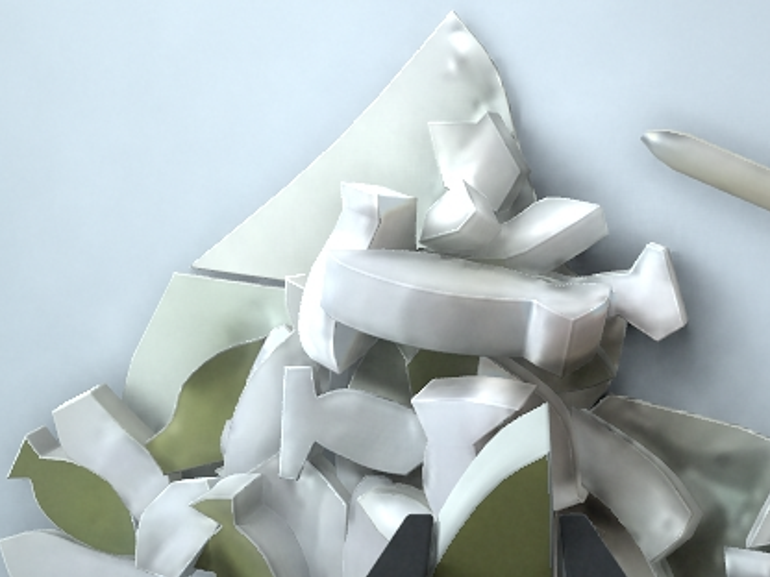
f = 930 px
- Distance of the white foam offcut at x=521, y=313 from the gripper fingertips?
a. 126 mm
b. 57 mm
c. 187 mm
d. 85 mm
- b.
